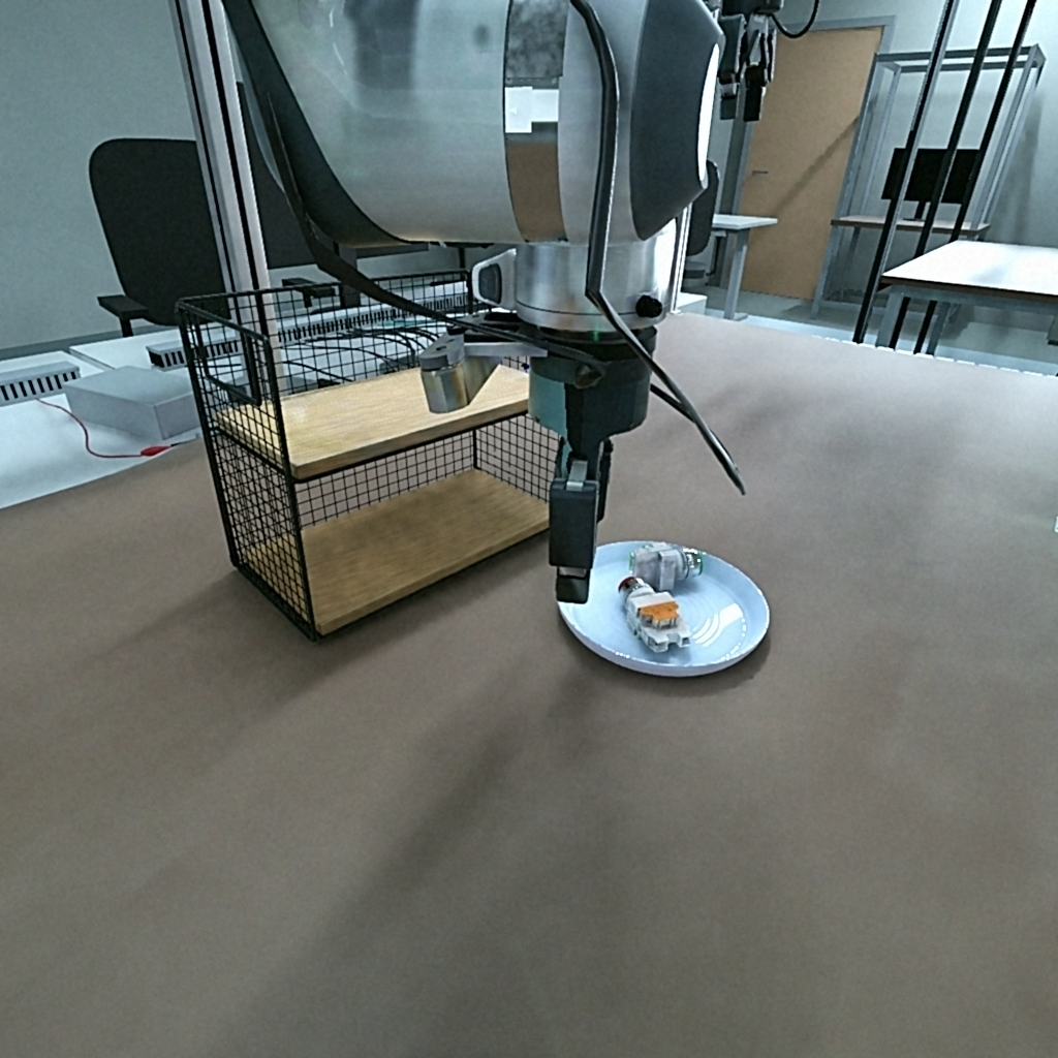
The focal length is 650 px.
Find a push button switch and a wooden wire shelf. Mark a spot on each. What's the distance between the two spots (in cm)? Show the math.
Push button switch: pixel (648, 608), depth ≈ 53.6 cm
Wooden wire shelf: pixel (453, 540), depth ≈ 64.8 cm
Difference across the image ≈ 18.3 cm
Depth difference = 64.8 - 53.6 = 11.2 cm
Distance = √(difference across the image² + depth difference²) = √(18.3² + 11.2²) = 21.5 cm
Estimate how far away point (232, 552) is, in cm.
61.7
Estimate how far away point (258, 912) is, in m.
0.349
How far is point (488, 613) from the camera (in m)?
0.581
